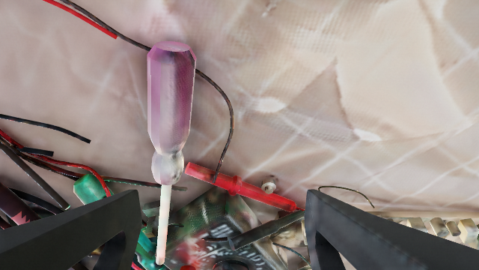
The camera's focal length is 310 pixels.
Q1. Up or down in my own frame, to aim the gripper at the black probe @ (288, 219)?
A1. down

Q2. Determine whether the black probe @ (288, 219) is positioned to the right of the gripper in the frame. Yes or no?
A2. yes

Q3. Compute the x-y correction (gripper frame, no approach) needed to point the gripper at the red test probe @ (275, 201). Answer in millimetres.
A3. right 32 millimetres, down 67 millimetres

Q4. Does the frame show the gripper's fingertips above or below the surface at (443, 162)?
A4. below

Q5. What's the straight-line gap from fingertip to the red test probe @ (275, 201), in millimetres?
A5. 128 millimetres

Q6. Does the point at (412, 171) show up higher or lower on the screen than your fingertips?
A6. higher

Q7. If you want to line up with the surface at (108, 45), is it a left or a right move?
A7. left

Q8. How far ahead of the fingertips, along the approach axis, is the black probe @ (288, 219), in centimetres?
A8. 9.9 centimetres

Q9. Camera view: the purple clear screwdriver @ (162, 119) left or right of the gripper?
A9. left

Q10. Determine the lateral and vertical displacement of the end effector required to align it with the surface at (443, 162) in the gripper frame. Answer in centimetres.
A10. right 14.6 centimetres, down 3.4 centimetres

